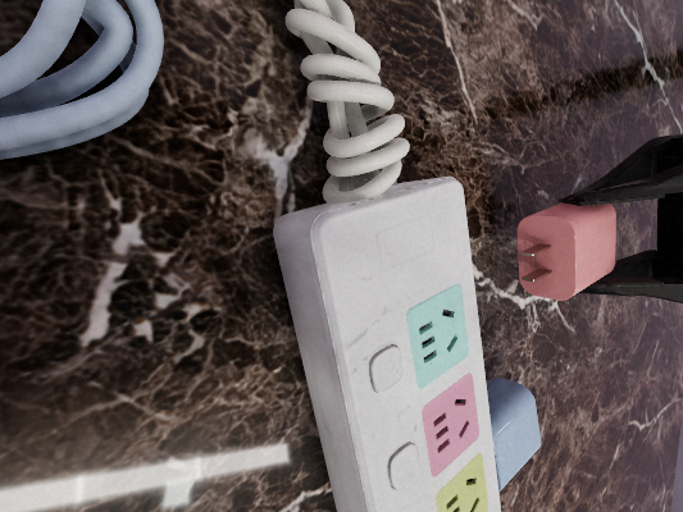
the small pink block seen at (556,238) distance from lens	7.5 inches
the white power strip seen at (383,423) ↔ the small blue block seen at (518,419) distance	4.1 inches
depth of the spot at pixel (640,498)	17.5 inches
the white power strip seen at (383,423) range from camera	5.6 inches
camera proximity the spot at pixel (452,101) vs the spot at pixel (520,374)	The spot at pixel (452,101)
